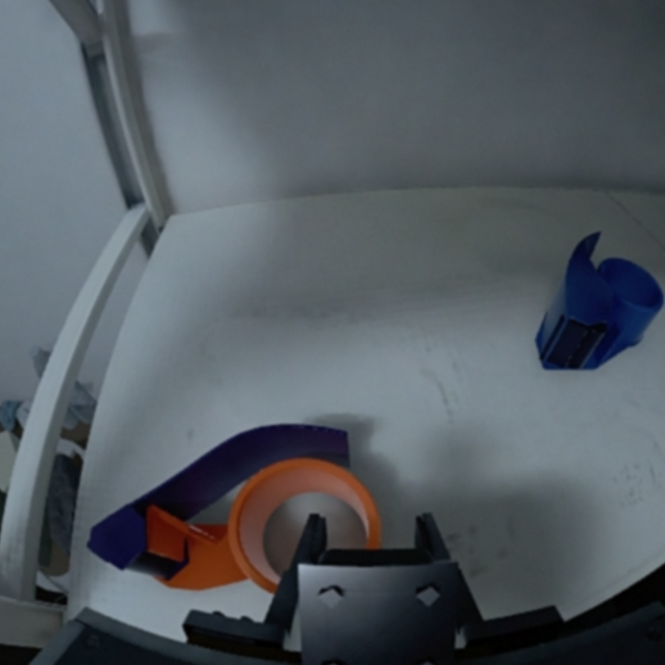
### what depth is the blue tape dispenser located at (x=596, y=321) at
Use centimetres. Number only.
21.2

### what depth is point (x=113, y=537) at
Use centimetres. Number only.
14.6

### what depth is point (x=265, y=460) at
Use centimetres. Number only.
21.6

### what depth is point (x=314, y=540) at
Use centimetres. Number only.
12.7

### what depth is point (x=257, y=493) at
Use centimetres. Number only.
17.9

### what depth is point (x=318, y=531) at
Use centimetres. Number only.
13.3

### What's the range from the camera to point (x=635, y=343) (centimetres)? Number only.
26.0

